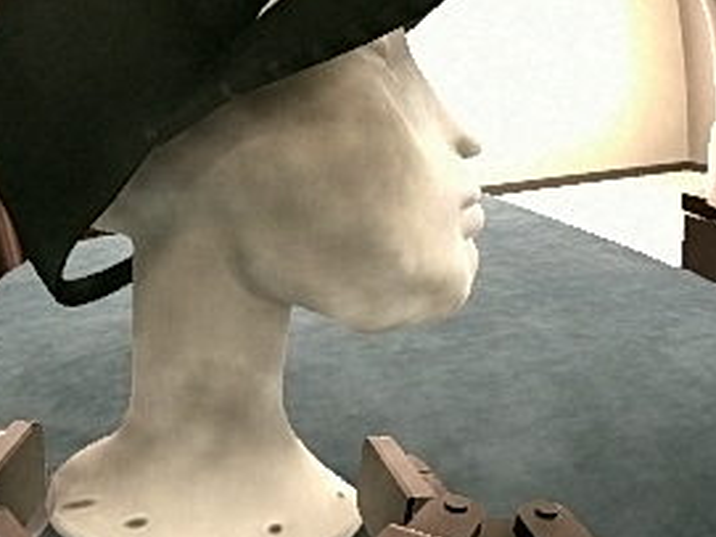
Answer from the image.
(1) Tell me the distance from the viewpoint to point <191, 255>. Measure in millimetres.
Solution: 182 mm
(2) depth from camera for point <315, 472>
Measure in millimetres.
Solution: 219 mm
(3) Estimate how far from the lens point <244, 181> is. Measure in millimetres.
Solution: 157 mm
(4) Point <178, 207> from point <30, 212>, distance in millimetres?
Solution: 47 mm
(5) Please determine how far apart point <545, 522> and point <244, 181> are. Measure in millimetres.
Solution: 117 mm
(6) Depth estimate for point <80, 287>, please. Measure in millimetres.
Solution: 227 mm
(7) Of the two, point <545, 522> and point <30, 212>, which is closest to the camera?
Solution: point <545, 522>
